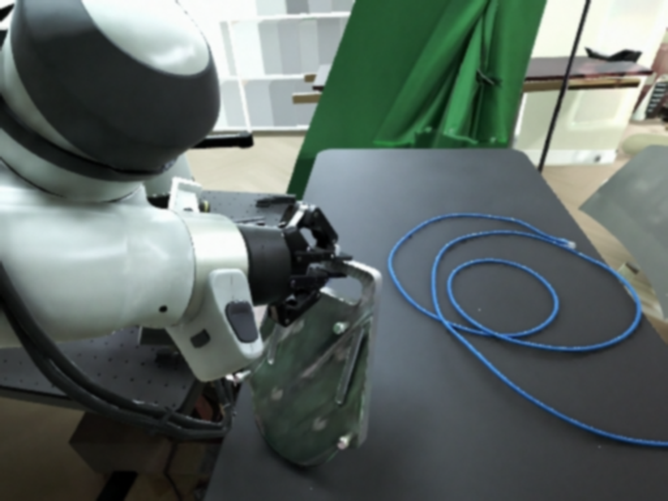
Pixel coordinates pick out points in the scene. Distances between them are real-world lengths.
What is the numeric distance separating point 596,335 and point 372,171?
2.460ft

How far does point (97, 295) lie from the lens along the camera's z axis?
0.702 feet

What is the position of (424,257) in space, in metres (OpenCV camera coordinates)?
(0.201, 0.016, 0.850)

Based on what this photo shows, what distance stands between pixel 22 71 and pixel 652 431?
2.466ft

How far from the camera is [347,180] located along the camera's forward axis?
116.3cm

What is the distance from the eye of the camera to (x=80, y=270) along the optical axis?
0.675ft

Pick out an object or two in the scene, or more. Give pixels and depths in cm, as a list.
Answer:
- blue cable [523,394]: 54.8 cm
- slotted plate [321,418]: 47.5 cm

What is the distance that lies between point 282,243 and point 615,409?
55.1 cm

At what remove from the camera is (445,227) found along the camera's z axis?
0.940 meters

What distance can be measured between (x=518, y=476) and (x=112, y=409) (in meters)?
0.492

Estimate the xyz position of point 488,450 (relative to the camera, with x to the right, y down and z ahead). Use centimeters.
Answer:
(20.7, 26.8, 51.5)

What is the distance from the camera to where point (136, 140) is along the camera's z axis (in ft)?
0.625

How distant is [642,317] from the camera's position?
2.252 feet

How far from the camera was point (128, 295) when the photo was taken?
0.228 m

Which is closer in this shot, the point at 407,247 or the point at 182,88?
the point at 182,88

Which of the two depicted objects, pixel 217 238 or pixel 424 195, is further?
pixel 424 195

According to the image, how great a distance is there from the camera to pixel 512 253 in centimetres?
84.8

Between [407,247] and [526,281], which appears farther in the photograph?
[407,247]
